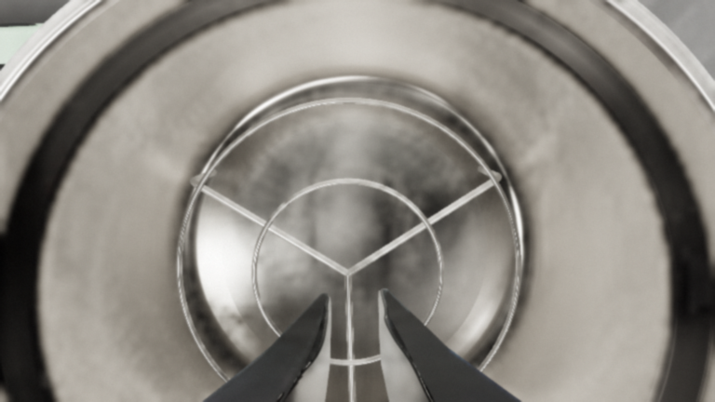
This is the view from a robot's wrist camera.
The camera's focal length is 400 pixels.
does the gripper's pointing line pass within 22 mm of the surface at x=417, y=163
Format: JSON
=> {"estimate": false}
Is the surface at x=165, y=162 positioned less than 160 mm from the arm's fingertips? Format: JSON
=> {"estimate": true}
What move in the plane at right angles to the fingers makes the tool tip face the surface at x=253, y=130 head-on in mm? Format: JSON Use signs: + is left and up.
=> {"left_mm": 31, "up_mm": 53}
From this vantage point, how far off is the surface at x=417, y=163 in mm? Format: JSON
=> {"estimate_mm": 153}
